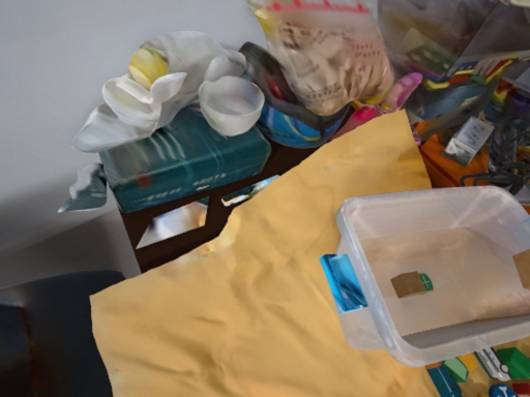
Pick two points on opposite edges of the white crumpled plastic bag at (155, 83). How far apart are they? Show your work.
True size ≈ 25.3 cm
Edge pixels: (74, 137), (217, 43)
Apparent size = √((217 − 74)² + (137 − 43)²) = 171 px
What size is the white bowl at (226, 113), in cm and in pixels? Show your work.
True size ≈ 10.2 cm
Edge pixels: (202, 113), (263, 96)
Apparent size = √((263 − 202)² + (113 − 96)²) = 63 px
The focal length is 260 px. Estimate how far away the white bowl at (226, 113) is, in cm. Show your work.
Distance = focal length × true size ÷ apparent size = 260 × 10.2 ÷ 63 = 42.1 cm
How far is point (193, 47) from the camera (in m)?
0.370
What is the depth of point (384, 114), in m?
0.496
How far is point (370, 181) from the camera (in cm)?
47.8
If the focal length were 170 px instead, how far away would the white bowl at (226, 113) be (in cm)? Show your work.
Distance = focal length × true size ÷ apparent size = 170 × 10.2 ÷ 63 = 27.5 cm
